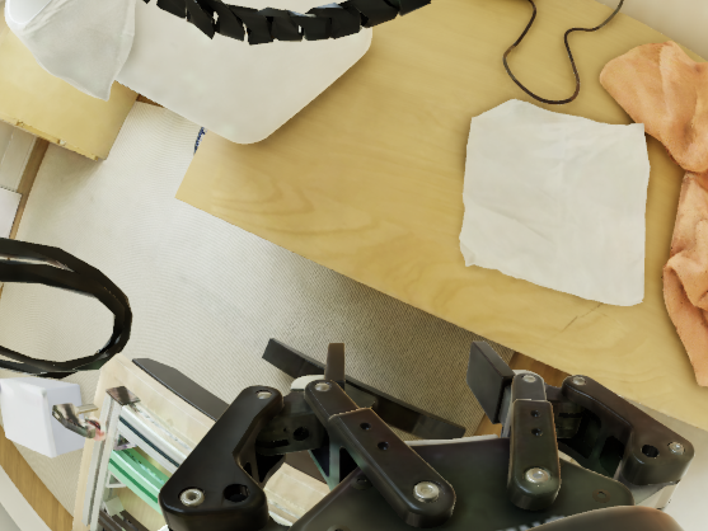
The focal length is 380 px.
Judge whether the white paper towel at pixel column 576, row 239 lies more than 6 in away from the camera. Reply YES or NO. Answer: YES
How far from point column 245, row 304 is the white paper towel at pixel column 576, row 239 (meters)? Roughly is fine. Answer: Best guess: 1.06 m.
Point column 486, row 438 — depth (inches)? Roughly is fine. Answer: That's 4 in.
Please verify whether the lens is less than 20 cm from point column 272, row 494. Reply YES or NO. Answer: NO
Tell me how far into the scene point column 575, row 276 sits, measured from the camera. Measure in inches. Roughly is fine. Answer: I'd say 13 in.
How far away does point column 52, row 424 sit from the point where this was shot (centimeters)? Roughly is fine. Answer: Somewhere near 112 cm.
